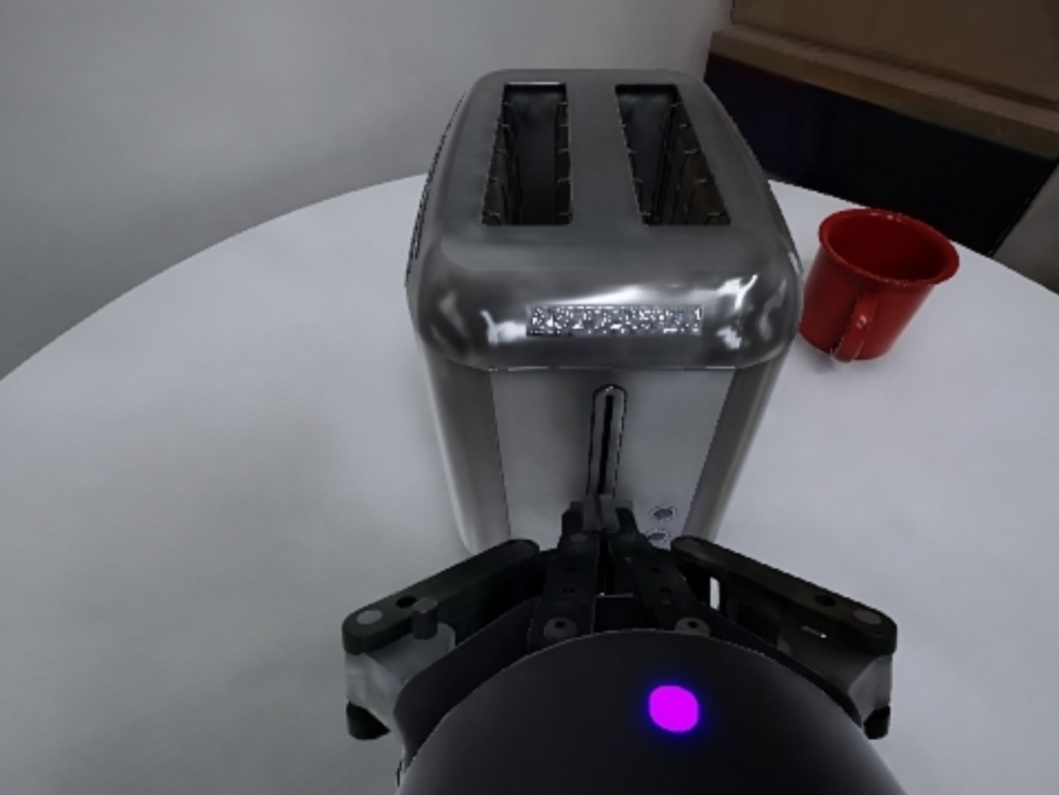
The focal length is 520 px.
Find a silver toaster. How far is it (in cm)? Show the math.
Position in the image: (633, 289)
Edges: (410, 313), (803, 304)
Size in the image = √((803 - 410)² + (313 - 304)²) = 393 px
Real size ≈ 12.9 cm
Distance = focal length × real size / size in the image = 520 × 12.9 / 393 = 17.1 cm
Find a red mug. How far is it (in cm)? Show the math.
Position in the image: (862, 298)
Edges: (809, 343), (912, 219)
Size in the image = √((912 - 809)² + (343 - 219)²) = 161 px
Real size ≈ 11.5 cm
Distance = focal length × real size / size in the image = 520 × 11.5 / 161 = 37.1 cm
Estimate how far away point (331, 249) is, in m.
0.497
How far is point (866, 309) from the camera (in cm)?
34.7
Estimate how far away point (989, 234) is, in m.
0.751
